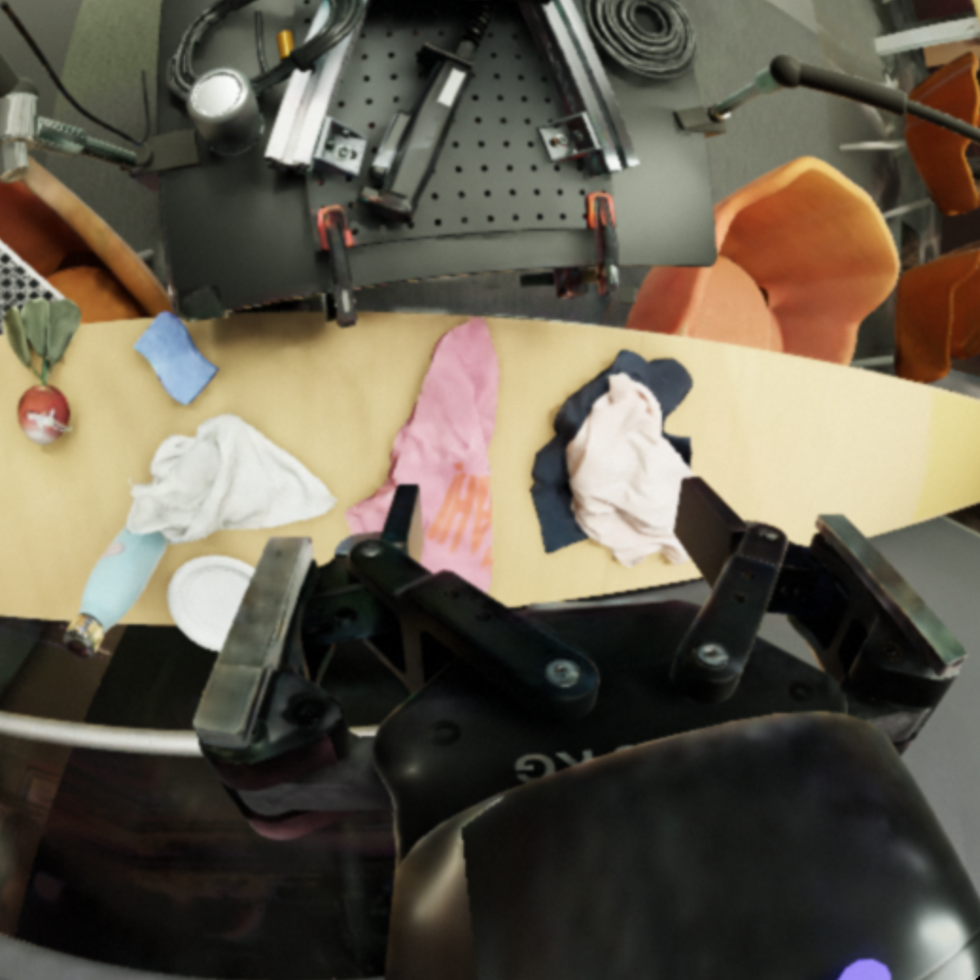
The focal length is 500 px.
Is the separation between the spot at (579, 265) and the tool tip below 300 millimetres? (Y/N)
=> N
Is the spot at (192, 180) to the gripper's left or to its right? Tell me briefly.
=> The spot at (192, 180) is positioned to the gripper's left.
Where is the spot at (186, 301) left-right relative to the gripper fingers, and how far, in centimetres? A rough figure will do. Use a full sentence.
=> The arm's lateral step to align the jaws with the spot at (186, 301) is 28 centimetres left.
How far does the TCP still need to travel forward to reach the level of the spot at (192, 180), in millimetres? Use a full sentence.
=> Ignoring sideways offset, the spot at (192, 180) is ahead of the fingertips along the gripper's axis by 271 millimetres.
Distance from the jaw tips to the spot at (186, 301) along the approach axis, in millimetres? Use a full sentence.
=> The approach depth from the fingertips to the spot at (186, 301) is about 259 millimetres.
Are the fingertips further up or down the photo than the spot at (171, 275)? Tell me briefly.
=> In the photo, the fingertips appear further down.
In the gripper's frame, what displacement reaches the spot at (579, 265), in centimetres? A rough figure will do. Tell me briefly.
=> Shift 9 centimetres right, 8 centimetres up and 37 centimetres forward.
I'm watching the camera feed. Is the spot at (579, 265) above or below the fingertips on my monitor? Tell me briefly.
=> In the photo, the spot at (579, 265) is above the fingertips.
